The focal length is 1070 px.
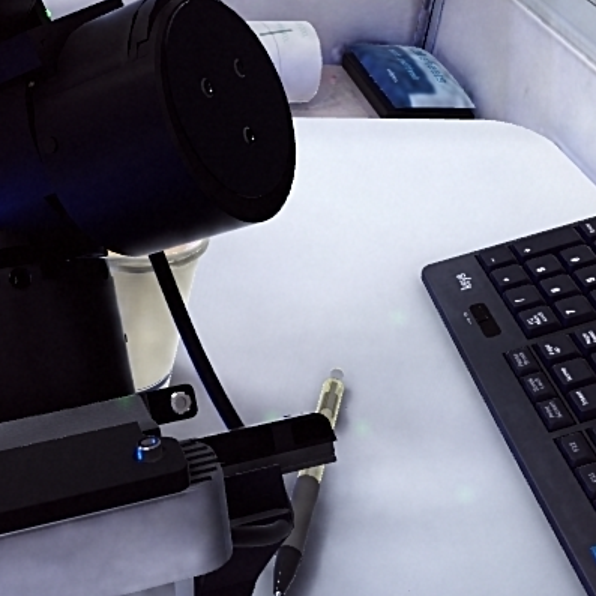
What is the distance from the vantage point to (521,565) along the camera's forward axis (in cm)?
43.8

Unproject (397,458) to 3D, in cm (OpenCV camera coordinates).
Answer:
(4.4, 7.1, 47.8)

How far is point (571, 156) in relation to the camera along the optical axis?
772 mm

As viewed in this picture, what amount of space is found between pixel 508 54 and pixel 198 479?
2.268 feet

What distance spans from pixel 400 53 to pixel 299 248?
0.396 m

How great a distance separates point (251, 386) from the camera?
1.652 ft

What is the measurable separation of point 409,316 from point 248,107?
302mm

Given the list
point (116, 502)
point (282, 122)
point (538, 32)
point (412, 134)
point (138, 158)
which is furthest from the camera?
point (538, 32)

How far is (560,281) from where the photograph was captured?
1.845 feet

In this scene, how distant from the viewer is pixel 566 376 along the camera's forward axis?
50.9 centimetres

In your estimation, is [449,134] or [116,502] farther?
[449,134]

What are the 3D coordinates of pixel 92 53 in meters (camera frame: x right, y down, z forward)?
(-0.052, -0.062, 0.267)

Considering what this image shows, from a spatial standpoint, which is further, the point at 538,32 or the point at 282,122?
the point at 538,32

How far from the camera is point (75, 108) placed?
26.6 centimetres

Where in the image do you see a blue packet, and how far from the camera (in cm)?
(403, 78), 90.2 cm

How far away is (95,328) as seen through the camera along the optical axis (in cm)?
30.4

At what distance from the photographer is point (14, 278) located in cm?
29.8

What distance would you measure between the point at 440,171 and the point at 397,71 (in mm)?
224
